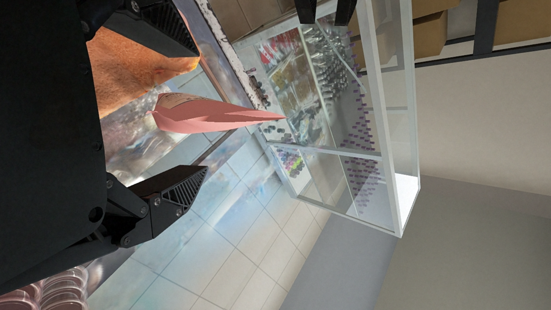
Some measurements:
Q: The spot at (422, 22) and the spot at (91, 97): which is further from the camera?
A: The spot at (422, 22)
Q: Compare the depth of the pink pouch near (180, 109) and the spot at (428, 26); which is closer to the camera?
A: The pink pouch near (180, 109)
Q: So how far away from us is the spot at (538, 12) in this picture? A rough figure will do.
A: Around 108 cm
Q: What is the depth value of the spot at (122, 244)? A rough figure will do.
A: Around 9 cm
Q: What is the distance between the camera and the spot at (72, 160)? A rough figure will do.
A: Around 6 cm
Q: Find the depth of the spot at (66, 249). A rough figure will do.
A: Around 8 cm
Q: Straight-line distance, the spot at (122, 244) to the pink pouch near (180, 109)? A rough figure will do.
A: Around 16 cm
